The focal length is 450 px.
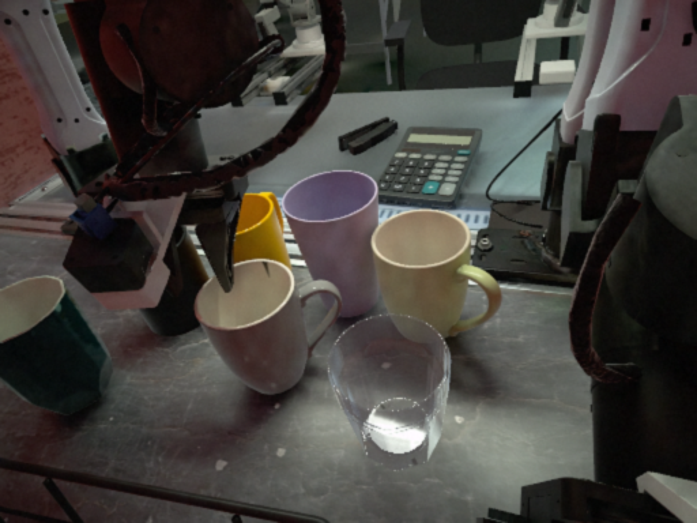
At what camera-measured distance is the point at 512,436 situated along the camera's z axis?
0.333m

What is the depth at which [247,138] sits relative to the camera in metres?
0.866

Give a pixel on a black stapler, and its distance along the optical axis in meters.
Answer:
(381, 131), 0.747 meters

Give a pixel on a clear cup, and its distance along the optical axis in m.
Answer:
[388, 390], 0.360 m

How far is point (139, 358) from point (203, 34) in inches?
14.02

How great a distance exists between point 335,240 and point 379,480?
0.188 meters

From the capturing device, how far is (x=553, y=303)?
16.76 inches

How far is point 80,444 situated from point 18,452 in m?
0.058

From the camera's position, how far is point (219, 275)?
340 millimetres

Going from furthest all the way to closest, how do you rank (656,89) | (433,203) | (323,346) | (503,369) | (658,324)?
(433,203)
(323,346)
(503,369)
(656,89)
(658,324)

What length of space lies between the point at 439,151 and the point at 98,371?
0.500 meters

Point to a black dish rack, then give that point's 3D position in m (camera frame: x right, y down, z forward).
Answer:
(232,507), at (-0.053, 0.113, 0.204)

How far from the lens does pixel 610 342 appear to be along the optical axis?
0.630ft

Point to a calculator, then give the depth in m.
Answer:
(411, 169), 0.621 m

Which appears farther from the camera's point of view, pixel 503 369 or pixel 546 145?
pixel 546 145

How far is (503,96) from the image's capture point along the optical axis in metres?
0.830

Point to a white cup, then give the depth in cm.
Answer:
(275,320), 33.1 cm

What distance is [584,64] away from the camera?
0.321 meters

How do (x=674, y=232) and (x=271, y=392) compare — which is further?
(x=271, y=392)

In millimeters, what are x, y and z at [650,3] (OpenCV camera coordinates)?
(133, -114, 197)

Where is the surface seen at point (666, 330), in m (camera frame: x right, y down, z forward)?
(0.115, 0.025, 0.161)

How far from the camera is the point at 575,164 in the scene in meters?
0.244
